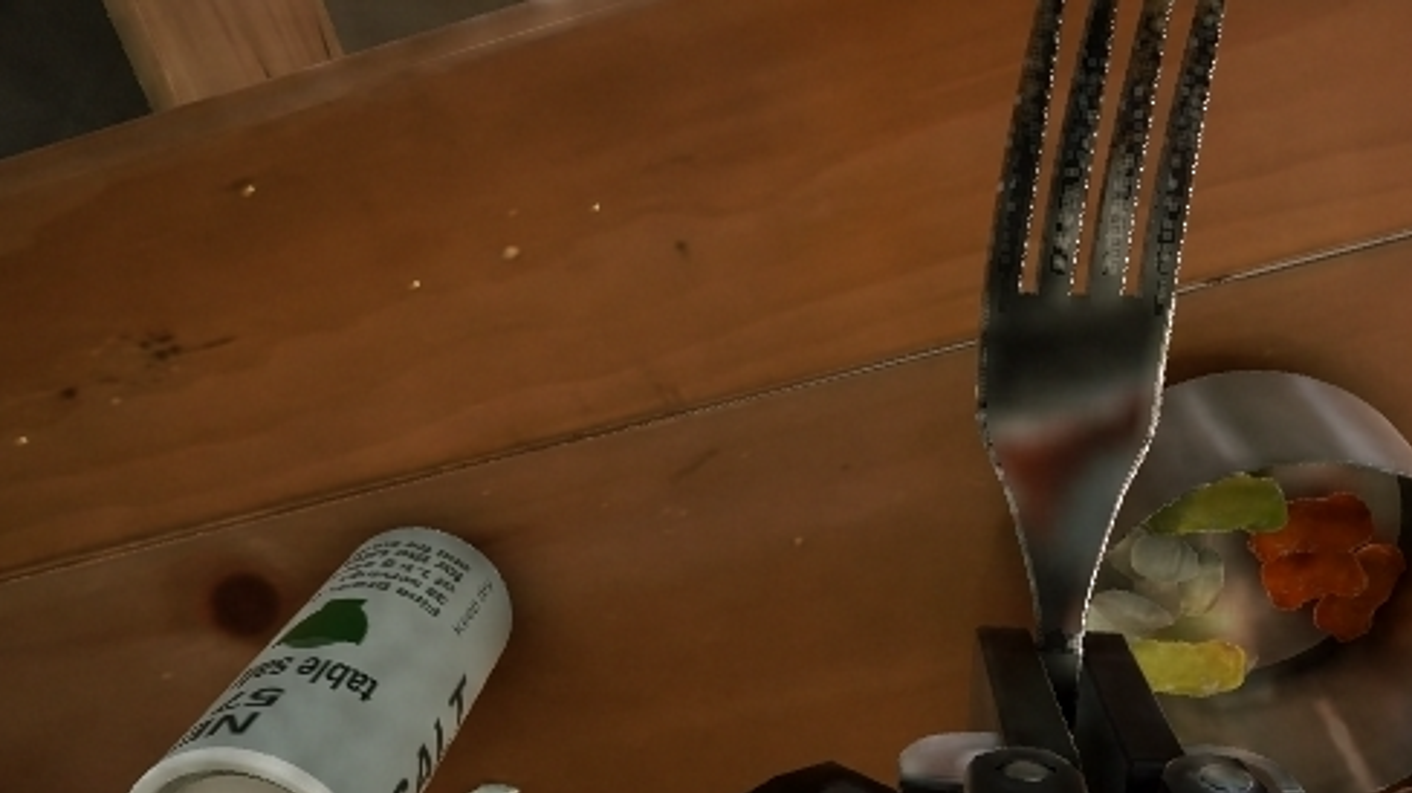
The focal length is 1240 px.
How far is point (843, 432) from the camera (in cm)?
27.2
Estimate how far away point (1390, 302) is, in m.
0.255
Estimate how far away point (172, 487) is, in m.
0.286
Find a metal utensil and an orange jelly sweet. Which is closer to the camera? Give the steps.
Metal utensil: at (1083, 450), depth: about 15.4 cm
Orange jelly sweet: at (1346, 615), depth: about 27.1 cm
Compare the depths: 15.4 < 27.1
Answer: metal utensil
